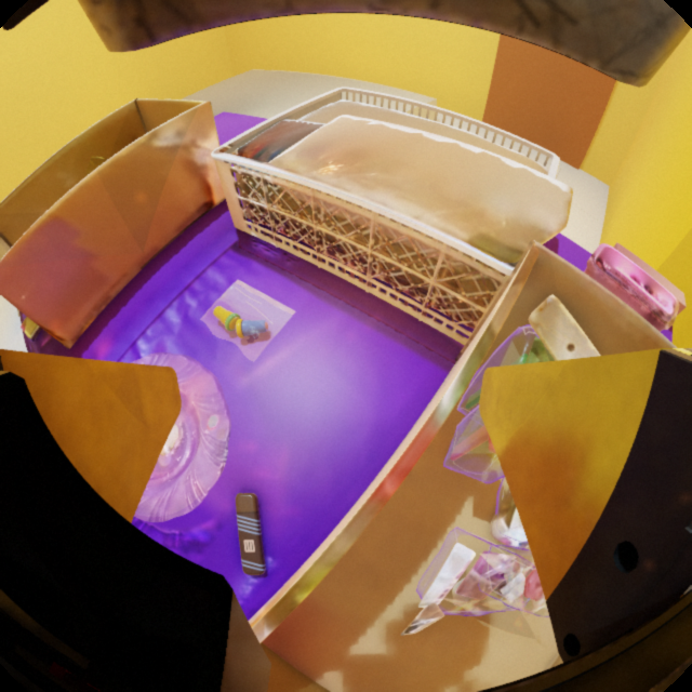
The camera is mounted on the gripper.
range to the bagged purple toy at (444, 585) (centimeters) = 19.3
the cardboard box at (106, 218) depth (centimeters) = 33.4
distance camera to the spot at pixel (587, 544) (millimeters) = 39
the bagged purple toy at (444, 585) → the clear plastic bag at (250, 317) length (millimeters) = 328
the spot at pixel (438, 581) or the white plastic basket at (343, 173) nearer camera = spot at pixel (438, 581)
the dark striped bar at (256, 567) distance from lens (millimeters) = 241
